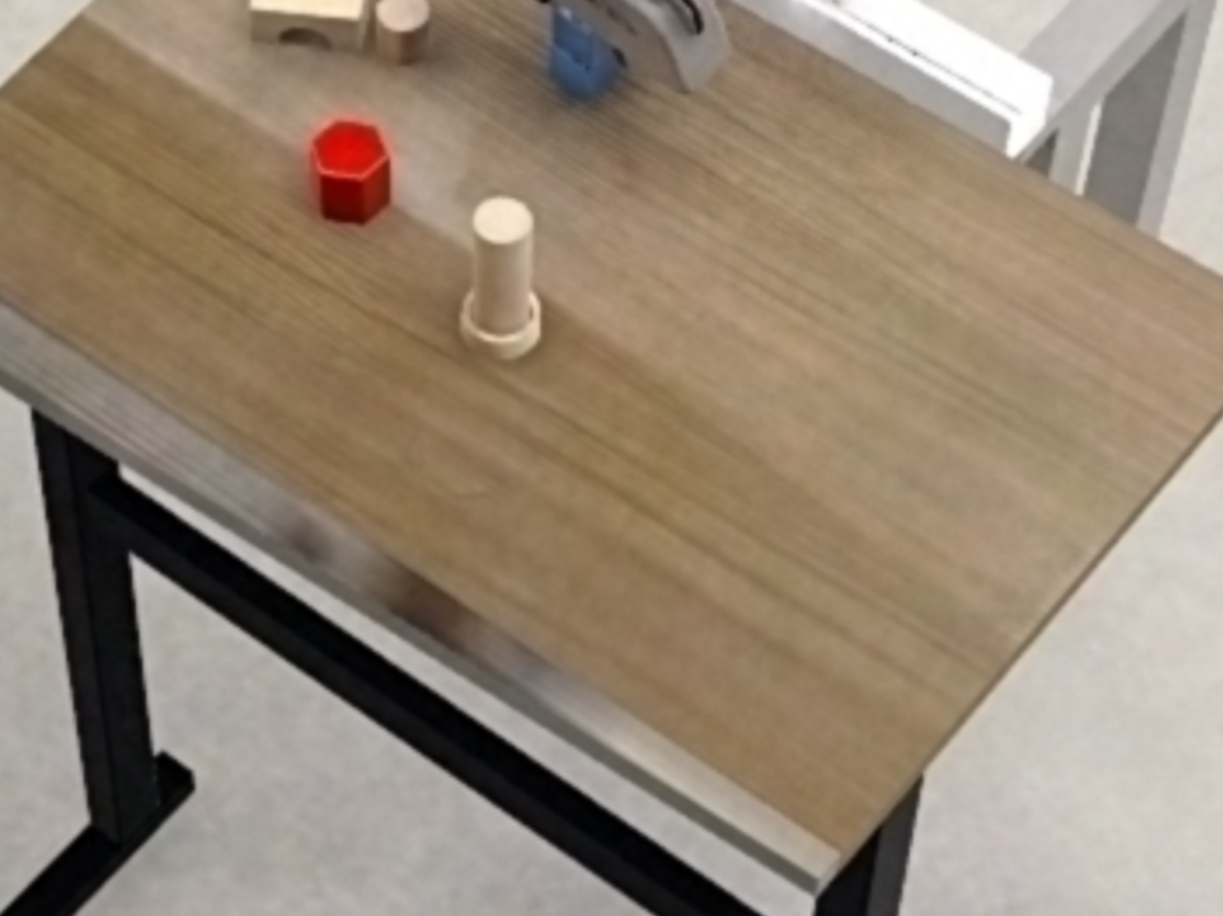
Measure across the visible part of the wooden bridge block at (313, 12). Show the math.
Actual span ≈ 6.4 cm
Edge pixels: (251, 5), (368, 19)
Span in the image = √((368 - 251)² + (19 - 5)²) = 118 px
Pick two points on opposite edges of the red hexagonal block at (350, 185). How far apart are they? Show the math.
Actual span ≈ 5.2 cm
Edge pixels: (350, 122), (350, 222)
Span in the image = 222 - 122 = 100 px
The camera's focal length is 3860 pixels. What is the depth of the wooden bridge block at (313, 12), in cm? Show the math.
Depth = focal length · actual span / span in the image = 3860 · 6.4 / 118 = 209.4 cm
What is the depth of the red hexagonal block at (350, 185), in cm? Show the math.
Depth = focal length · actual span / span in the image = 3860 · 5.2 / 100 = 200.7 cm
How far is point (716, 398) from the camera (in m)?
1.946
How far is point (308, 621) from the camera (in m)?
2.213
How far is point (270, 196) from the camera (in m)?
2.033
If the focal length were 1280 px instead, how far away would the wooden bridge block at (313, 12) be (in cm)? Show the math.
Depth = focal length · actual span / span in the image = 1280 · 6.4 / 118 = 69.4 cm
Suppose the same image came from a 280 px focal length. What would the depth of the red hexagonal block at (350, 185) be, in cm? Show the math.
Depth = focal length · actual span / span in the image = 280 · 5.2 / 100 = 14.6 cm
